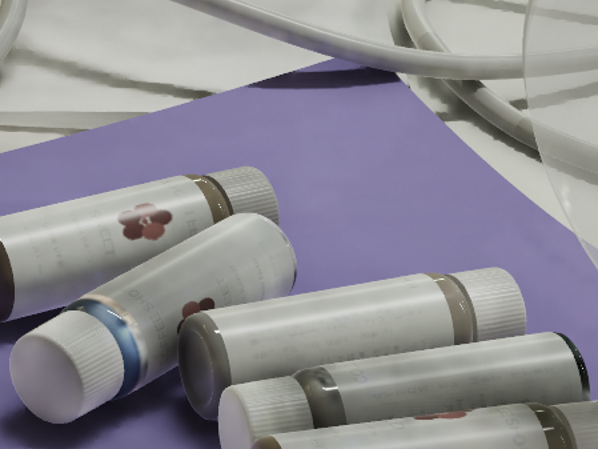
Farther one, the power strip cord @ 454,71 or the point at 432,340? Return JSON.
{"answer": "power strip cord @ 454,71"}
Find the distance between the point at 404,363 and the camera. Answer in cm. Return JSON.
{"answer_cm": 48.2}
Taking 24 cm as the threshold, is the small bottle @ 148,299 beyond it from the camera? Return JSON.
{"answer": true}
